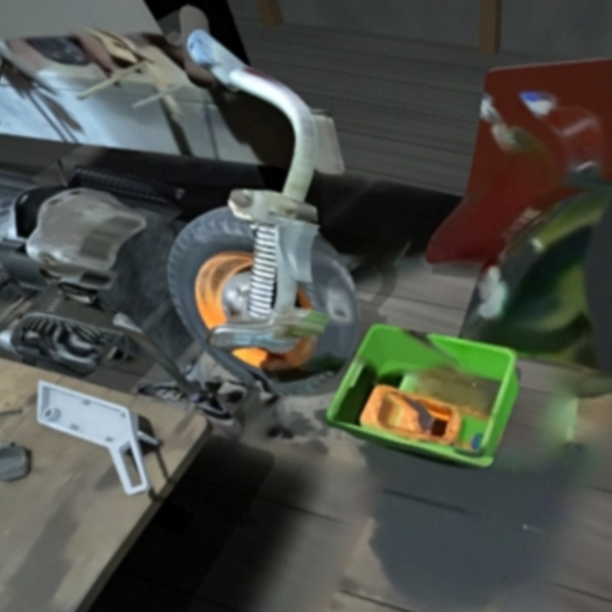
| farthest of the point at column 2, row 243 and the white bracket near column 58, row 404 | the point at column 2, row 243 |
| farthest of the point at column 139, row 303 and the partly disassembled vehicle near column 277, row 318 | the point at column 139, row 303 |
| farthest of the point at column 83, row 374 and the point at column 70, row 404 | the point at column 83, row 374 |
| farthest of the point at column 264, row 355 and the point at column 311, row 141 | the point at column 264, row 355 |
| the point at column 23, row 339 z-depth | 40.2 in |
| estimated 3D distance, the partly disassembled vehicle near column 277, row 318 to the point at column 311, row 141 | 10.8 in |
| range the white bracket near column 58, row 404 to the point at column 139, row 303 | 13.3 in |
